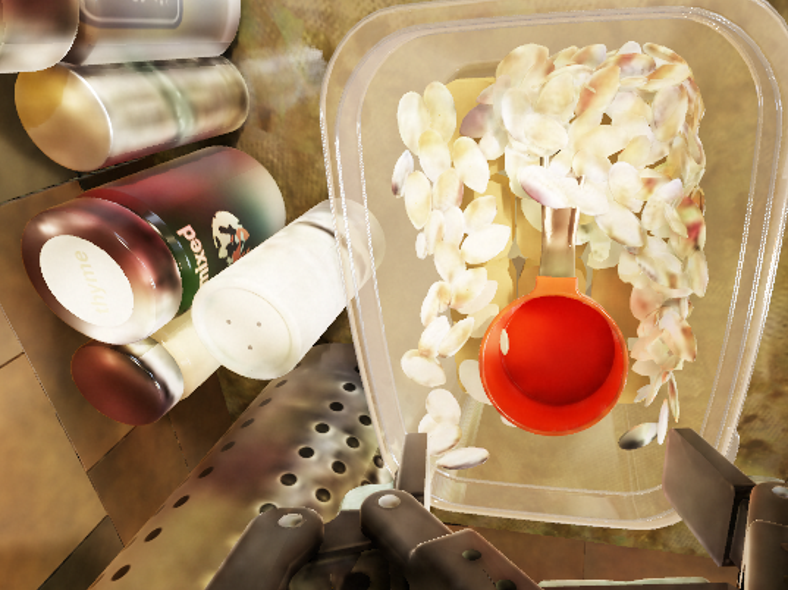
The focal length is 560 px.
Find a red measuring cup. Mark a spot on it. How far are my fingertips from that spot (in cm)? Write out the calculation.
Where the fingertips would meet: pixel (543, 451), depth ≈ 17.0 cm
Red measuring cup: pixel (549, 357), depth ≈ 23.2 cm
Ahead = object depth − fingertip depth = 23.2 − 17.0 = 6.2 cm
Right of the fingertips ≈ 1.1 cm
Down from the fingertips ≈ -3.0 cm
Straight-line distance = √(ahead² + right² + down²) = √(6.2² + 1.1² + (-3.0)²) = 7.0 cm
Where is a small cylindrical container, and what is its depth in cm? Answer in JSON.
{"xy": [134, 104], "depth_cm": 16.9}
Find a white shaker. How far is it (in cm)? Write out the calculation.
Pixel: (247, 319)
Edges: (250, 251), (315, 343)
Apparent span = √((315 − 250)² + (343 − 251)²) = 113 px
True span ≈ 3.7 cm
Distance from the camera = focal length × true span / apparent span = 560 × 3.7 / 113 = 18.3 cm
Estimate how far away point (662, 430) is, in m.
0.22
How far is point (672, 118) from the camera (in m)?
0.18
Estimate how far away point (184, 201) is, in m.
0.19
